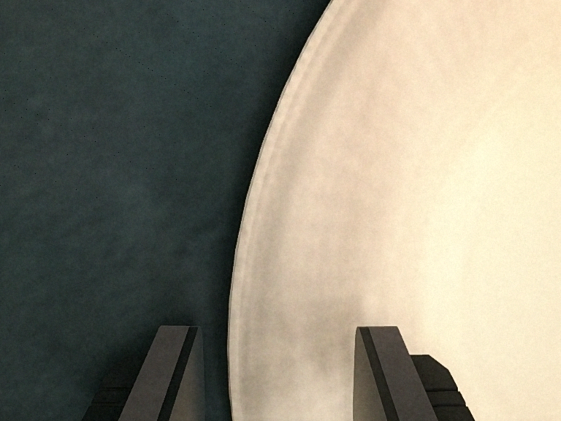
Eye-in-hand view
(1) How far back from the lens is the point at column 379, row 62 in m? Roughly is fine. Format: JSON
Solution: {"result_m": 0.12}
(2) How far back from the lens is the point at column 288, row 205 in m? Roughly is fine. Format: JSON
Solution: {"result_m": 0.11}
(3) How far back from the lens is the point at column 398, row 325 in m? Roughly is fine. Format: JSON
Solution: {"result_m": 0.14}
(4) How far back from the lens is the point at column 184, row 331 in m? Roughly is fine. Format: JSON
Solution: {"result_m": 0.11}
(5) How far back from the lens is the point at column 257, row 97 in m? Roughly is fine. Format: JSON
Solution: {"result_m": 0.12}
(6) How far back from the lens is the point at column 529, row 212 in m? Roughly is fine. Format: JSON
Solution: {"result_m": 0.16}
(7) Measure the point at column 184, row 331 to the point at column 529, row 212, straight line. I need it in m. Roughly is fine. Format: JSON
Solution: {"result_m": 0.09}
